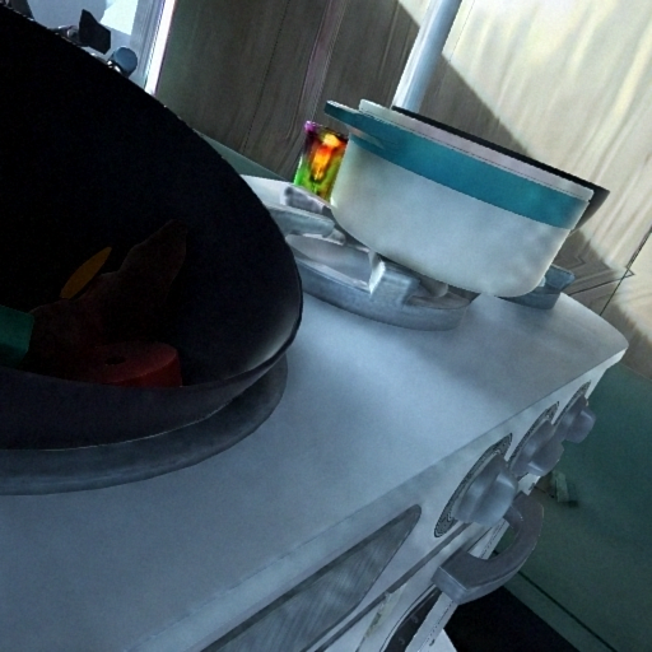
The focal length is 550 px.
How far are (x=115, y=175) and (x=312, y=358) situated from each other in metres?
0.115

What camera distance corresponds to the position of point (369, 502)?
0.139 meters

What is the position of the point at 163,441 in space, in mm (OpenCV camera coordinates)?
(-38, 27, 128)

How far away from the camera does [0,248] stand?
202mm

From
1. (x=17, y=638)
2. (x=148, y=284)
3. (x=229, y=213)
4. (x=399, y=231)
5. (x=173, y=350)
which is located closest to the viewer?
(x=17, y=638)

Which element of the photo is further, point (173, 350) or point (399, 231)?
point (399, 231)

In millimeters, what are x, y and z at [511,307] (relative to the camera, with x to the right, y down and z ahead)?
(126, -13, 375)

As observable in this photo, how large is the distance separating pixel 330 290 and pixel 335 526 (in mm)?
141

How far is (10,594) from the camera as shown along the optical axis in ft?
0.286

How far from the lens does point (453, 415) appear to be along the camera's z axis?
19.8 centimetres

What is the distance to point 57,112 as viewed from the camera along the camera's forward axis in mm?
218

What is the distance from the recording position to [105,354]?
174 millimetres

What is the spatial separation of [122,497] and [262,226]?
128mm

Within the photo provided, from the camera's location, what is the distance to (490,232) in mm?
237

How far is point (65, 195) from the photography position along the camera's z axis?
0.226m

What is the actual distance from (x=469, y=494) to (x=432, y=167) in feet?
0.463

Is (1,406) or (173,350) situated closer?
(1,406)
